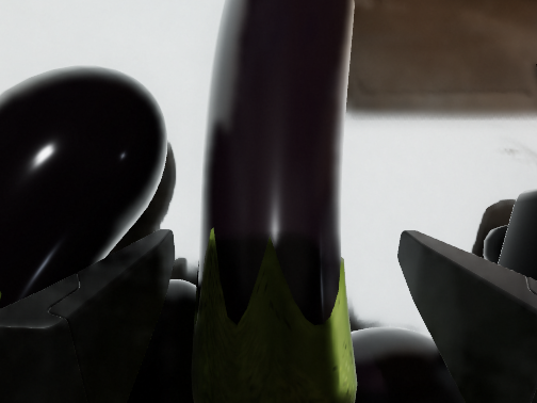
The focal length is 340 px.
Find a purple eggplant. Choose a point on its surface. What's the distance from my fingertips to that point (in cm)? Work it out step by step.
Where the fingertips would meet: at (285, 245), depth ≈ 10.9 cm
Purple eggplant: at (291, 47), depth ≈ 12.2 cm
Forward = object depth - fingertip depth = 12.2 - 10.9 = 1.3 cm
Right of the fingertips ≈ 0.3 cm
Down from the fingertips ≈ -6.8 cm
Distance = √(forward² + right² + down²) = √(1.3² + 0.3² + (-6.8)²) = 6.9 cm
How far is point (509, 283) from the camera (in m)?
0.069
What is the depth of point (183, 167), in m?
0.168
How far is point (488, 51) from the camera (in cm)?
24.0
